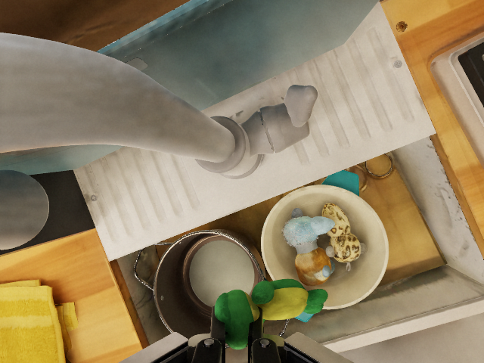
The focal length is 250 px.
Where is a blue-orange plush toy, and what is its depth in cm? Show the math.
Location: (307, 256)
Endpoints: (308, 216), (308, 285)
Apparent span = 285 - 216 = 69 px
Actual span ≈ 7.6 cm
Distance from the camera = focal length × actual span / apparent span = 250 × 7.6 / 69 = 27.5 cm
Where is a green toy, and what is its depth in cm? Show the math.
Location: (264, 294)
Endpoints: (224, 324), (317, 288)
Apparent span = √((317 - 224)² + (324 - 288)²) = 100 px
Actual span ≈ 6.1 cm
Distance from the camera = focal length × actual span / apparent span = 250 × 6.1 / 100 = 15.2 cm
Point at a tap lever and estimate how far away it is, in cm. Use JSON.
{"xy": [291, 126], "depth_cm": 16.9}
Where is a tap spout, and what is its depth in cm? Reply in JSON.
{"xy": [57, 82], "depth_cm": 4.1}
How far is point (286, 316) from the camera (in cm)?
16.4
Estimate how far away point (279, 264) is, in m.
0.30
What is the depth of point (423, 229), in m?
0.29
